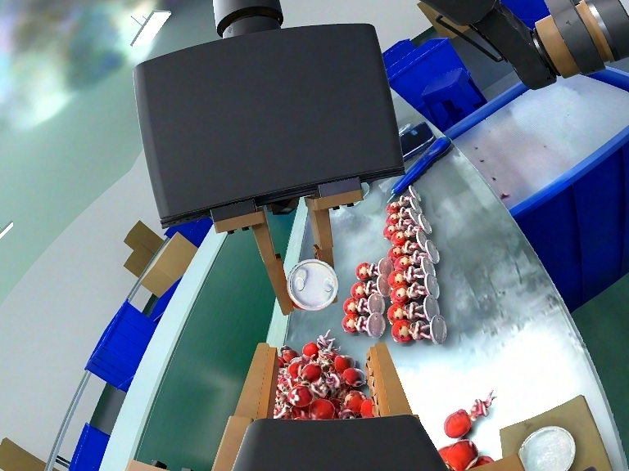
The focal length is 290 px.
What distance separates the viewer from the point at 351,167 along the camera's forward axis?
144mm

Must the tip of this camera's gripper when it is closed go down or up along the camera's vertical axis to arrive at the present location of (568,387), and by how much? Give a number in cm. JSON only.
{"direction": "down", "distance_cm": 5.0}

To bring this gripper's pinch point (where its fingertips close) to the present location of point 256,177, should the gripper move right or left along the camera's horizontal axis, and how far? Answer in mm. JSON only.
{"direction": "left", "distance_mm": 31}

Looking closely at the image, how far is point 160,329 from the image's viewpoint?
3.018 feet

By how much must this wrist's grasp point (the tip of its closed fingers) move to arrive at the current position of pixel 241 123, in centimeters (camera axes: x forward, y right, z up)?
(2.7, -3.9, 10.2)

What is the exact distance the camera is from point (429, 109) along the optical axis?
1481mm

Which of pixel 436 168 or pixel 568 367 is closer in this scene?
pixel 568 367

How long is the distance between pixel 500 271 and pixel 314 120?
0.201 m

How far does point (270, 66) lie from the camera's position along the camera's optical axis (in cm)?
12.7

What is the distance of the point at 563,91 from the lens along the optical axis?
522 millimetres

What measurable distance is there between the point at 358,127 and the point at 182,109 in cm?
9.1

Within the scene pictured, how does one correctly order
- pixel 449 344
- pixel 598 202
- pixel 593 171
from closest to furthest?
pixel 449 344, pixel 593 171, pixel 598 202

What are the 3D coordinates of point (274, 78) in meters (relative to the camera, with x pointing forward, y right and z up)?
(0.129, -0.020, 0.079)

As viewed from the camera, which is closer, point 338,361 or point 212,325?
point 338,361

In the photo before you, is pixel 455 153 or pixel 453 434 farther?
pixel 455 153

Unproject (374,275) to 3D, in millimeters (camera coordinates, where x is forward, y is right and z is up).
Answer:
(321, 69, -46)

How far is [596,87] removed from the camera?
42.4 centimetres

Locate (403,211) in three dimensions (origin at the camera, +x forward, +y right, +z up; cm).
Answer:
(35.1, 11.2, 3.1)

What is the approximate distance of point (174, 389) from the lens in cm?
51.8

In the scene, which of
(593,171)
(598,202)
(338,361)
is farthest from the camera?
(598,202)

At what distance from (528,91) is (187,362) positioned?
1.191 m

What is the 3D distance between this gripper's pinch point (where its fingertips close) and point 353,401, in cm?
14.8

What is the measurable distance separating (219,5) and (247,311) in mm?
489

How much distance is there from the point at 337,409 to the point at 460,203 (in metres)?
0.257

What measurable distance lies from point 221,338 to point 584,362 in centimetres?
55.6

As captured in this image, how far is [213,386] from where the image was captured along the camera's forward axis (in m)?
0.421

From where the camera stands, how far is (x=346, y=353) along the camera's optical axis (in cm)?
28.3
